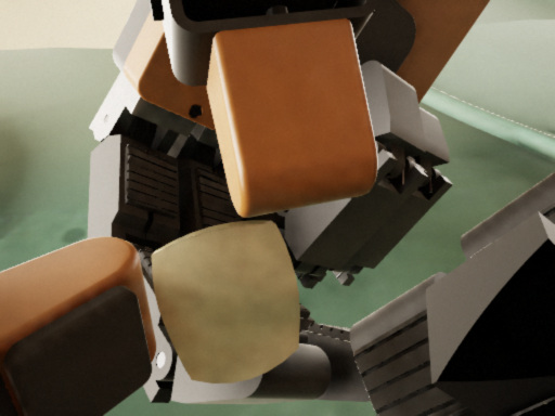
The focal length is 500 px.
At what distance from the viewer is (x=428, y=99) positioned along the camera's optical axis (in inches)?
15.83

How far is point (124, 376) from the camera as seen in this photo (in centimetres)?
8.6

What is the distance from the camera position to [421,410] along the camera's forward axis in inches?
3.46

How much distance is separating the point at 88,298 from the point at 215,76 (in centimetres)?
4.2

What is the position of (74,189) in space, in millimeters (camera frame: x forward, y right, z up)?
(317, -130, 12)

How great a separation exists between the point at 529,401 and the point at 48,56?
1.844 ft

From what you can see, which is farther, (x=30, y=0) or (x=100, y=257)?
(x=30, y=0)

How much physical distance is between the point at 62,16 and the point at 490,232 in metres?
1.94

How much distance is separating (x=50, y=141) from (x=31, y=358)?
13.00 inches

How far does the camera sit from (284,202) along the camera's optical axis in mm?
83

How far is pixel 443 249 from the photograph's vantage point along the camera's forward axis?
27.0cm

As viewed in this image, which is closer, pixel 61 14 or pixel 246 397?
pixel 246 397

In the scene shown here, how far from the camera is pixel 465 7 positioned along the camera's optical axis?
0.21 meters

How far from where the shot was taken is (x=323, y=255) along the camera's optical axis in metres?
0.19

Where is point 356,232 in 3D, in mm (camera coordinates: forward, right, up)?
(185, 29, -9)

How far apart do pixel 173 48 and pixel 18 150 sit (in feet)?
1.04

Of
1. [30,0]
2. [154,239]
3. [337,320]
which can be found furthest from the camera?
[30,0]

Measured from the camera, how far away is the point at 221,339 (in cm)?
9.4

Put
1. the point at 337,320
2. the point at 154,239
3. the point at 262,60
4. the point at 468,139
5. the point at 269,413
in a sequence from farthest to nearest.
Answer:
the point at 468,139
the point at 337,320
the point at 269,413
the point at 154,239
the point at 262,60

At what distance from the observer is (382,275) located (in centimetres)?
25.5

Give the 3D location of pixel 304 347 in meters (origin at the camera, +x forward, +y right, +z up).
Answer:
(0.116, 0.006, -0.033)

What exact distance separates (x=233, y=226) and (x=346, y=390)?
60 mm

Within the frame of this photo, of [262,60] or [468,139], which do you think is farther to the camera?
[468,139]
